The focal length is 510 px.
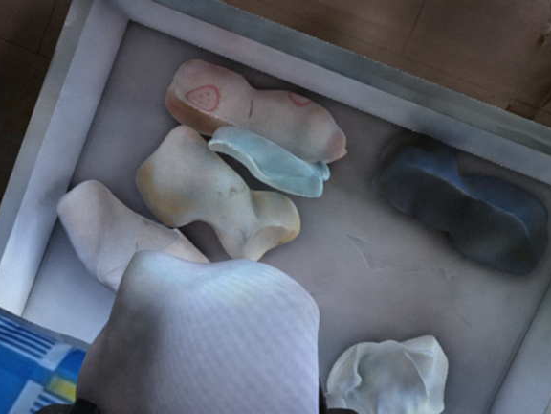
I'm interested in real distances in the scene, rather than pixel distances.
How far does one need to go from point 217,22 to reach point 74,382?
234 mm

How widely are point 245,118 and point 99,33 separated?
0.136 m

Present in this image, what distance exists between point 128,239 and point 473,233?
275 mm

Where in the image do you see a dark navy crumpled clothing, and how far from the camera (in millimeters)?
[503,222], 381 millimeters

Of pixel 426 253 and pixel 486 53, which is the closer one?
pixel 426 253

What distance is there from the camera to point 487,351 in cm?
44.7

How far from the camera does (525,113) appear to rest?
1.890 ft

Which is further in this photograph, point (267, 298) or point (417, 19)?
point (417, 19)

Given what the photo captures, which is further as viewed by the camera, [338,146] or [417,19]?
[417,19]

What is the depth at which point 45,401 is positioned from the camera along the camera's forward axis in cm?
22.6

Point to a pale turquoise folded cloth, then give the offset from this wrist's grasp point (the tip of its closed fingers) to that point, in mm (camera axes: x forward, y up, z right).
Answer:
(264, 162), offset (233, 88, 12)

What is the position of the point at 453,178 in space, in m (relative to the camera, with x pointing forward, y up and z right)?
(0.380, 0.021, 0.130)

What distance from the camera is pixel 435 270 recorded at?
44.5cm

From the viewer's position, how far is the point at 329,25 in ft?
1.913

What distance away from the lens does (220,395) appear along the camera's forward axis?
0.358 ft

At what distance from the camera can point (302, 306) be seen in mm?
116

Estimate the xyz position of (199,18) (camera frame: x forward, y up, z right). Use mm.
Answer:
(337, 125, -50)

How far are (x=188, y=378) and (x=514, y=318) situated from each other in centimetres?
40.6

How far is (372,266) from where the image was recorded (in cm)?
44.8
